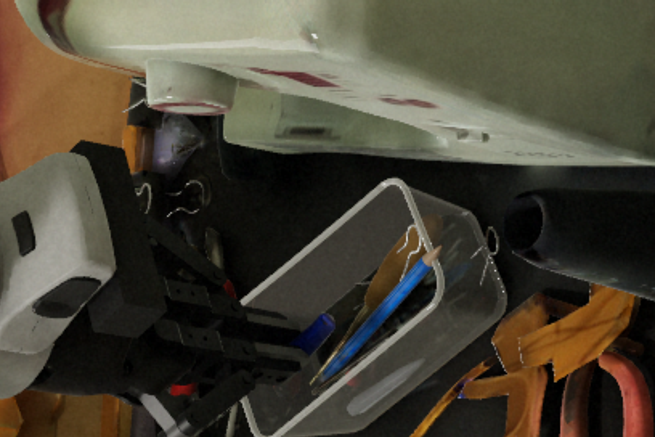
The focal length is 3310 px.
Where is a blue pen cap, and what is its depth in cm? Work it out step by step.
Position in the image: (309, 341)
Edges: (302, 348), (332, 318)
Size in the image = sqrt((332 - 302)^2 + (348 - 318)^2) = 42 px
Actual size ≈ 2.2 cm
Depth = focal length * actual size / size in the image = 3310 * 2.2 / 42 = 173.4 cm
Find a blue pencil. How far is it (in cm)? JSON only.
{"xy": [341, 355], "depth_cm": 169.2}
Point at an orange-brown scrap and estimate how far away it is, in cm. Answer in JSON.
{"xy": [589, 323], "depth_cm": 156.5}
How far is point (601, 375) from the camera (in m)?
1.592
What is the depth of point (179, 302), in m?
1.623
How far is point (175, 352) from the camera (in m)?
1.610
